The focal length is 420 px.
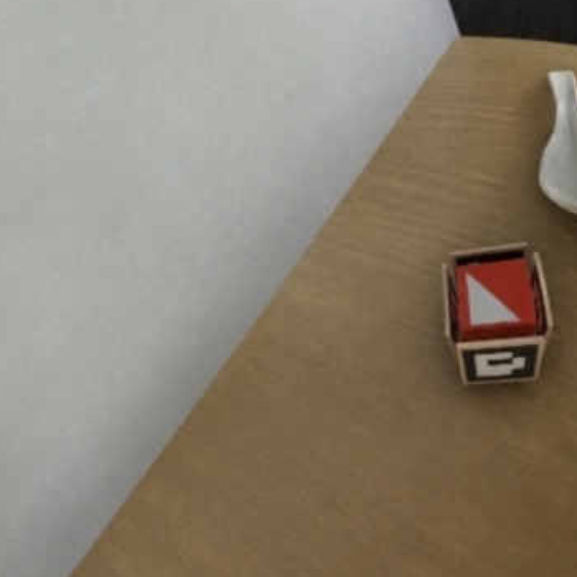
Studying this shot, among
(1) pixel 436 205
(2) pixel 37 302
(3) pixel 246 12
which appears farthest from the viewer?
(1) pixel 436 205

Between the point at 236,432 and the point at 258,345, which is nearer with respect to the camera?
the point at 236,432

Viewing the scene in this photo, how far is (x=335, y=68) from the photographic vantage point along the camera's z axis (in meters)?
0.199

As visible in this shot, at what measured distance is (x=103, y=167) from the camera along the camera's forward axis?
0.435 feet

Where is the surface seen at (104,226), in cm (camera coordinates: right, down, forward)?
(-6.5, -2.3, 13.9)

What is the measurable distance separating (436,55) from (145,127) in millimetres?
235

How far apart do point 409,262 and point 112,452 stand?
0.524 feet

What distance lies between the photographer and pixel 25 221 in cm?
11.8

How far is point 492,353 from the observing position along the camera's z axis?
0.395ft

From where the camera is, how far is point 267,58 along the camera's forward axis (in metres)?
0.168

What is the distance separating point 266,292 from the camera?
0.685ft

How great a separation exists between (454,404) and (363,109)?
0.544 feet

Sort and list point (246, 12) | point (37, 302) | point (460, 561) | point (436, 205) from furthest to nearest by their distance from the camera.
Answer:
point (436, 205) → point (246, 12) → point (37, 302) → point (460, 561)

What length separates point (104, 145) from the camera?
131 mm

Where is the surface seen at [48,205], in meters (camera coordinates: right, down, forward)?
(-0.079, -0.030, 0.122)

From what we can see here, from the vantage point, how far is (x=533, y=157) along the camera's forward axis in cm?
18.3

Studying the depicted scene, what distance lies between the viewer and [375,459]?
142mm

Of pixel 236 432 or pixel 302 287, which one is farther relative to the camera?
pixel 302 287

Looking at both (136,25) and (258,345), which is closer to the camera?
(136,25)

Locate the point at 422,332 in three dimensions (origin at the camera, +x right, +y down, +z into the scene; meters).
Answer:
(0.054, 0.017, 0.162)

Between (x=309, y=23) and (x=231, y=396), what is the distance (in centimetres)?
18.4

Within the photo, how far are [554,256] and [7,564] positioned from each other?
284 mm

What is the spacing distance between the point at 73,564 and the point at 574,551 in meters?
0.227
